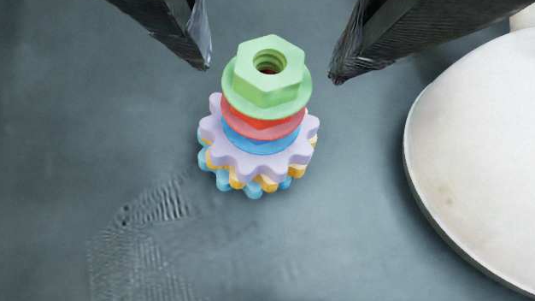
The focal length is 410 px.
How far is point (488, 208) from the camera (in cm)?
15.2
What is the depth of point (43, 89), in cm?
22.9
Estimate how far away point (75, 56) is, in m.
0.24
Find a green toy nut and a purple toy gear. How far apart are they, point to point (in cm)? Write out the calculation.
Green toy nut: at (251, 86), depth ≈ 14.2 cm
Purple toy gear: at (246, 162), depth ≈ 17.0 cm
Gap across the image ≈ 2.8 cm
Depth gap = 17.0 - 14.2 = 2.8 cm
Total distance = √(gap across the image² + depth gap²) = √(2.8² + 2.8²) = 4.0 cm
